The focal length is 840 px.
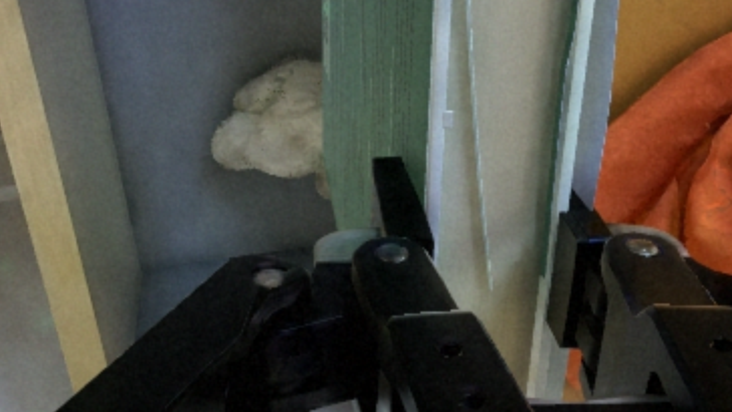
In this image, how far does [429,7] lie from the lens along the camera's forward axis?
132 millimetres

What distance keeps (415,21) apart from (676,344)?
71mm

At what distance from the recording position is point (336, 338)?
12.1 centimetres

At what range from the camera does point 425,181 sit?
14.1 cm

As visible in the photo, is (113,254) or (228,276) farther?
(113,254)

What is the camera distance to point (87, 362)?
514mm

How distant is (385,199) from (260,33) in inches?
19.41

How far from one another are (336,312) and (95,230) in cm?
44.7

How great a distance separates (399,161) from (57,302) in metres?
0.380

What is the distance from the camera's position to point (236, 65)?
0.626 meters

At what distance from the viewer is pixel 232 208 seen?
0.685 m

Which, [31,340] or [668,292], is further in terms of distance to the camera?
[31,340]

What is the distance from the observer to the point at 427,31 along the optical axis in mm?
134

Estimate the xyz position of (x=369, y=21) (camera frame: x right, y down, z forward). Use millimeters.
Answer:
(1, -45, 205)

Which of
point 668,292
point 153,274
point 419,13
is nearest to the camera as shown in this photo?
point 668,292

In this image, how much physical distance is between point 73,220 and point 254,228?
237 mm

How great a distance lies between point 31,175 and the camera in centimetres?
44.6

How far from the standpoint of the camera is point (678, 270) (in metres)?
0.123

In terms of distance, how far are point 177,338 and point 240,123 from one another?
0.509 meters

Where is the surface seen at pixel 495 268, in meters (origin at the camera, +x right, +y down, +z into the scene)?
(0.023, 0.011, 0.151)

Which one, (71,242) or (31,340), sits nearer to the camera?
(71,242)

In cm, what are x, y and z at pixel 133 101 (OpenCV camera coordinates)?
(-17.7, -7.9, 62.6)

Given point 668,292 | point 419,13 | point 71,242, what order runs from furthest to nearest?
1. point 71,242
2. point 419,13
3. point 668,292
